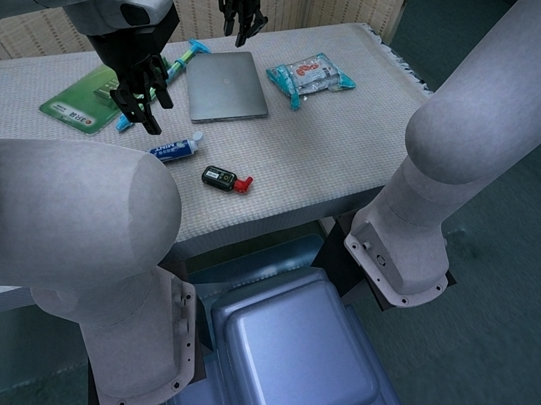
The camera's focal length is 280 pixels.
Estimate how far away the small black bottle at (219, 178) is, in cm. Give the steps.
Real span: about 7.7 cm
Edge pixels: (202, 172), (234, 184)
Span in the image = sqrt((234 - 202)^2 + (184 - 172)^2) = 34 px
Depth = focal length * real span / span in the image = 280 * 7.7 / 34 = 63.4 cm
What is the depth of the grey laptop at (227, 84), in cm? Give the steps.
Real span: about 21.2 cm
Edge pixels: (187, 88), (260, 82)
Span in the image = sqrt((260 - 187)^2 + (88 - 82)^2) = 73 px
Depth = focal length * real span / span in the image = 280 * 21.2 / 73 = 81.3 cm
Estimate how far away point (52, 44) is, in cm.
106.3
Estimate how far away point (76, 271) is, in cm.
18.4
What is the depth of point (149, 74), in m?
0.45
